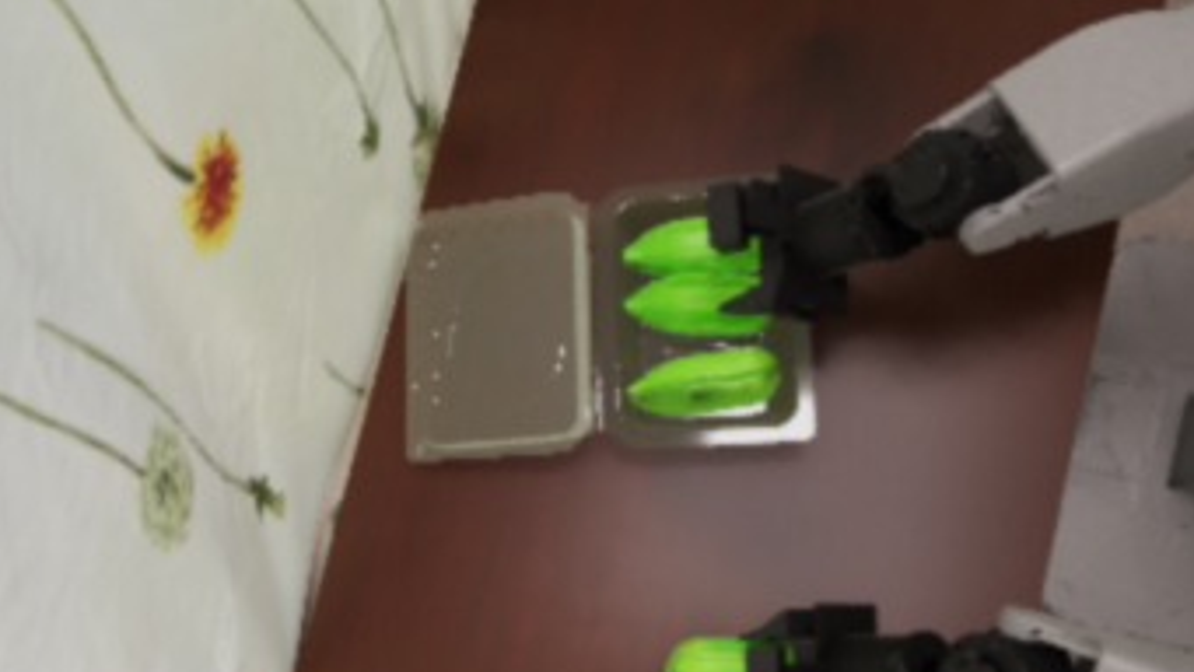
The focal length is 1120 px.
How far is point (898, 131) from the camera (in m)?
0.975
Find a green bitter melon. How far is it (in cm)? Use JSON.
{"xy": [677, 383], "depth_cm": 92.7}
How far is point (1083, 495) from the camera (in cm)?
138.8
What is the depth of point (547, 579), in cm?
96.8
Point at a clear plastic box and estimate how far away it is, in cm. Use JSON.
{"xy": [519, 295], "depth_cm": 98.1}
